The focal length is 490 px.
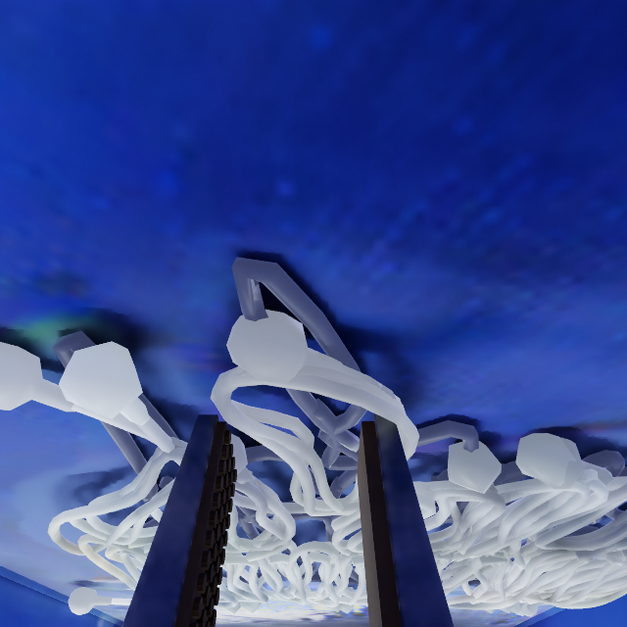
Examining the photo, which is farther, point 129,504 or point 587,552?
point 587,552

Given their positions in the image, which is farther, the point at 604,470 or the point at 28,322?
the point at 604,470

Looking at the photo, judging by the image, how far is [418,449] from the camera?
0.151m

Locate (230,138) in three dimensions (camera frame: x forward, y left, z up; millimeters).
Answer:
(70, 12, 25)

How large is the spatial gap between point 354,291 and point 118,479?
12.7 cm

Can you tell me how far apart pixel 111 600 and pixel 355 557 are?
0.194 meters

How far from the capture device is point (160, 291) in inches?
3.76

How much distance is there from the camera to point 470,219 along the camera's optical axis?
0.081 m

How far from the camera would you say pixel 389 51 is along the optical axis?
6.1cm

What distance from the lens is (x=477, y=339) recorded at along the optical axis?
0.107 meters

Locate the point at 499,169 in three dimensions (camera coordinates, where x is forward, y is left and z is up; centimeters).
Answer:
(7.4, -2.8, 2.2)

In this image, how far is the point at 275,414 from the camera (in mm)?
122

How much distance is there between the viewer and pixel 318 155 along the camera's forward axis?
0.072 m

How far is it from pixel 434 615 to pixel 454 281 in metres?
0.057

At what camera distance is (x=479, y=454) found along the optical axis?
0.140 m

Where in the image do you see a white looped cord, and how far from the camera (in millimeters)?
[263,353], 94 millimeters

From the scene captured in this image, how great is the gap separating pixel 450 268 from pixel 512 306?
1.8 cm

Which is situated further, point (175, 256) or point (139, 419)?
point (139, 419)
